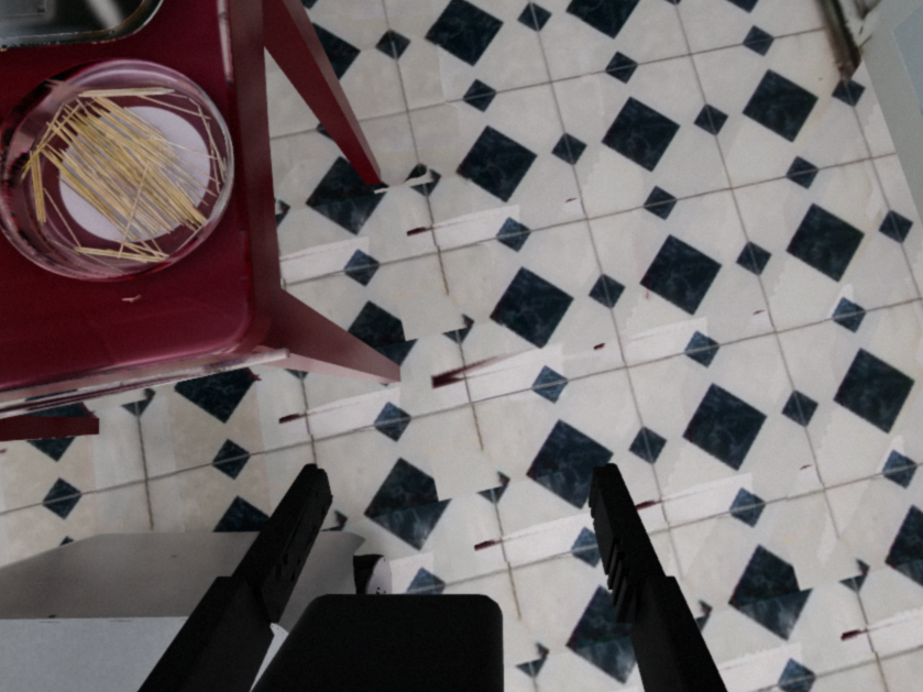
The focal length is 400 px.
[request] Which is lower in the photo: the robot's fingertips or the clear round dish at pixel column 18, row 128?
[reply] The robot's fingertips
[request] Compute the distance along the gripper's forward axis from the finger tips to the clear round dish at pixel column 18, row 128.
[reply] Around 21.8 cm
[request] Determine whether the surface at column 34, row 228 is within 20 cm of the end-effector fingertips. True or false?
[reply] False
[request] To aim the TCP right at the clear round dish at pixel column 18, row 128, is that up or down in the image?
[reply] Up
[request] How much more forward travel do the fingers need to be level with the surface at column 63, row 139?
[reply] Around 22.2 cm
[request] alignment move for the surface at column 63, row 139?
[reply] Left 28.7 cm and up 9.0 cm
